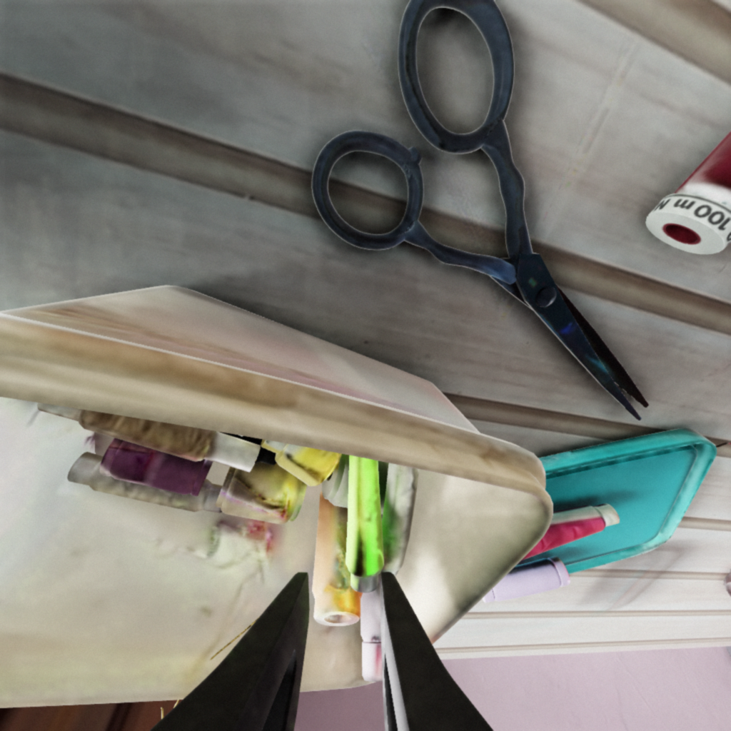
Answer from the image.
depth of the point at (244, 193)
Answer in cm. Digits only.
7.6
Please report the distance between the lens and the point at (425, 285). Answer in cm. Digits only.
9.2
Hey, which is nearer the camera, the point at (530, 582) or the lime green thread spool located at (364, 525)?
lime green thread spool located at (364, 525)
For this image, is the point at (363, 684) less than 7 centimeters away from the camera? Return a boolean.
false
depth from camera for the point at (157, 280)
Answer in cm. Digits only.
8.3
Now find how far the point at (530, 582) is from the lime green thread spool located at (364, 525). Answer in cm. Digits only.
12.2
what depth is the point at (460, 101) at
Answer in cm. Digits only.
7.2
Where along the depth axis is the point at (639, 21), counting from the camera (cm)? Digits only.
6.8
